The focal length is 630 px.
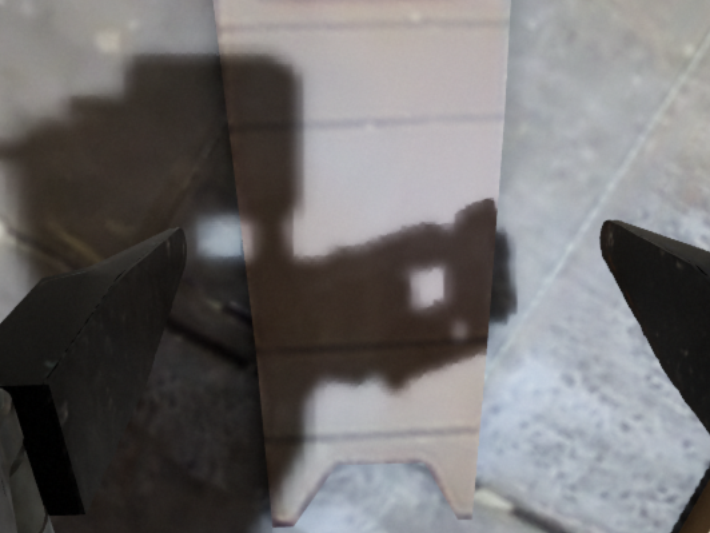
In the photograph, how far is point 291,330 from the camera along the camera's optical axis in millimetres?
185

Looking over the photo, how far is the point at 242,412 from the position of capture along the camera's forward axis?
19.3 centimetres

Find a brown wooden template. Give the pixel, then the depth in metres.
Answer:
[375,155], 0.179 metres

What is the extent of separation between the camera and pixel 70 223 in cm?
18.5

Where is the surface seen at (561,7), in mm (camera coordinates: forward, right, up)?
(179, 59, 75)

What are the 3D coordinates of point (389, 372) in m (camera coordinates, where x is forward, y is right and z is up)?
(0.187, 0.010, -0.031)

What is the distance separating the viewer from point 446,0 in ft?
0.57

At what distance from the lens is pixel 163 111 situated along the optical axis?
0.18m

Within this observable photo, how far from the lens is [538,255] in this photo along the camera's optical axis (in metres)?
0.19

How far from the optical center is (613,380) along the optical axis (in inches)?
7.60

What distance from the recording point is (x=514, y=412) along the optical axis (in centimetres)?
19.4

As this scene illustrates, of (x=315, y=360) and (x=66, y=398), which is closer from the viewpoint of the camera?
(x=66, y=398)

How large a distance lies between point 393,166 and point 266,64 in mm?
45

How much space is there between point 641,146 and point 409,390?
0.10 meters

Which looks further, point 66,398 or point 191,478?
point 191,478

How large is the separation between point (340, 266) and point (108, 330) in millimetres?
98

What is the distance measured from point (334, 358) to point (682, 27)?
0.14 meters

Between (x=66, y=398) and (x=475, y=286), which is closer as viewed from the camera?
(x=66, y=398)
